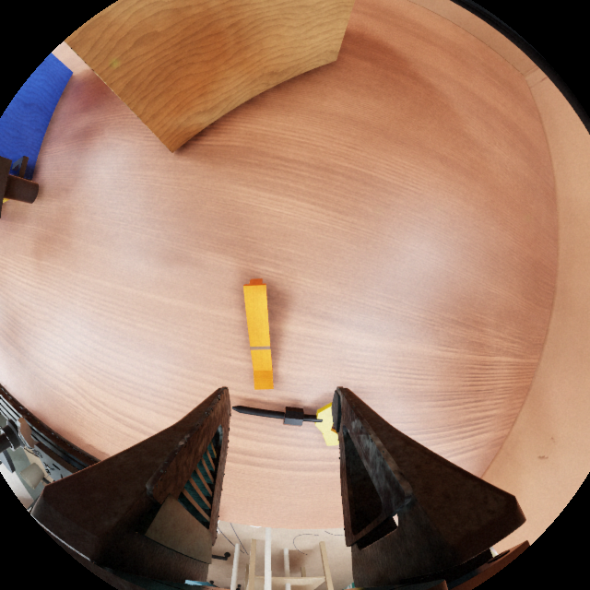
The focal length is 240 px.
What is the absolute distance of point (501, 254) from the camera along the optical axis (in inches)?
6.72

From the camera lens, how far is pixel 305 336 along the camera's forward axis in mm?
166

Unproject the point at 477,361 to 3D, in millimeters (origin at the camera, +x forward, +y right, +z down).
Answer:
(181, 183, 67)

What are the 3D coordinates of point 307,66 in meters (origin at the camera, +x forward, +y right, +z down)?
(0.133, 0.010, -0.192)

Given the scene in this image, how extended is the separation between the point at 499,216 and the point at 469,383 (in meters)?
0.173

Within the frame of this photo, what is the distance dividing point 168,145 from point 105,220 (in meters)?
0.082

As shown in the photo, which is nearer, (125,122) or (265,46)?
(265,46)

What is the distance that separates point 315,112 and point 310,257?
0.119 m

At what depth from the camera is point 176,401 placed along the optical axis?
166 millimetres

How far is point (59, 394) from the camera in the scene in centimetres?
15.9

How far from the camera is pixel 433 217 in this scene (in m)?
0.163

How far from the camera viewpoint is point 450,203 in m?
0.162

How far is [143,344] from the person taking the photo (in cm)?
16.0

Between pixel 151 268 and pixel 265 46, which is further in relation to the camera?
pixel 151 268

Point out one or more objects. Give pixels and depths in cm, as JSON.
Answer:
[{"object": "weathercock", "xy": [324, 418], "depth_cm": 16.4}, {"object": "orange strip", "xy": [257, 311], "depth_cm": 14.7}]

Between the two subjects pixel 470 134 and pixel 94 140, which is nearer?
pixel 94 140

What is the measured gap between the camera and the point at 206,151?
0.147 meters
